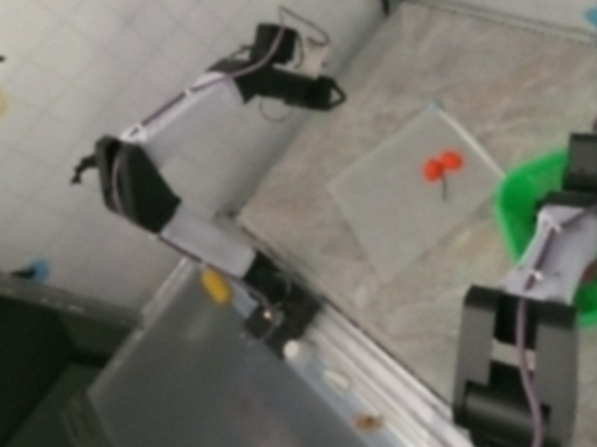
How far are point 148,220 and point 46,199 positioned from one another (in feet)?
1.25

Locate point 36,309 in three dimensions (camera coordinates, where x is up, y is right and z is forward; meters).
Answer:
(-0.206, -0.655, 1.510)

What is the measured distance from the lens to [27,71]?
898 millimetres

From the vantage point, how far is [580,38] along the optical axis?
2.893 feet

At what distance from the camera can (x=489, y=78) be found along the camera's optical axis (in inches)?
37.74

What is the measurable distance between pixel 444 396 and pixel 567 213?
426mm

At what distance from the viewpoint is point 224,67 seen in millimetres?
801

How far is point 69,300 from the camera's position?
44.27 inches

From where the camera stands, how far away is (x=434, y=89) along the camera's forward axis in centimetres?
103.1

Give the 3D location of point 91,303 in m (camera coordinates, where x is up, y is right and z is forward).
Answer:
(-0.151, -0.401, 1.160)

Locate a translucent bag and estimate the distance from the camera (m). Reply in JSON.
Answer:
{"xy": [414, 207], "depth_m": 0.949}

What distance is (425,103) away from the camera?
103.2 cm

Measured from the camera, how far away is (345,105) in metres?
1.17
